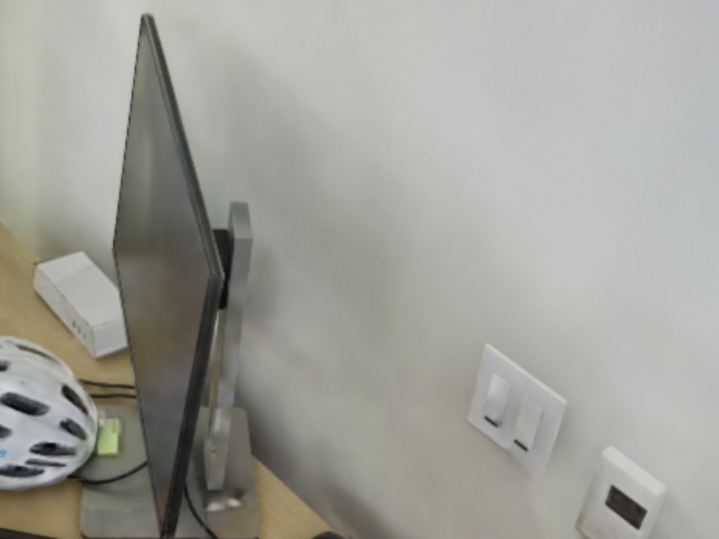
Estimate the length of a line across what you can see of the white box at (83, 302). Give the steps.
Actual span ≈ 9.6 cm
Edges: (62, 321), (112, 278)
Span in pixels = sqrt((112 - 62)^2 + (321 - 278)^2) = 66 px
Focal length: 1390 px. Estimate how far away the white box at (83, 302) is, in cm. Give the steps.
Depth = focal length * actual span / span in pixels = 1390 * 9.6 / 66 = 202.2 cm
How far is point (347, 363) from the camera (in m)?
1.73
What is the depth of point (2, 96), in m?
2.19
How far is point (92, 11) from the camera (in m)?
1.90
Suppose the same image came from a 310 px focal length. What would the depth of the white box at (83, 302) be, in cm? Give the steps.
Depth = focal length * actual span / span in pixels = 310 * 9.6 / 66 = 45.1 cm
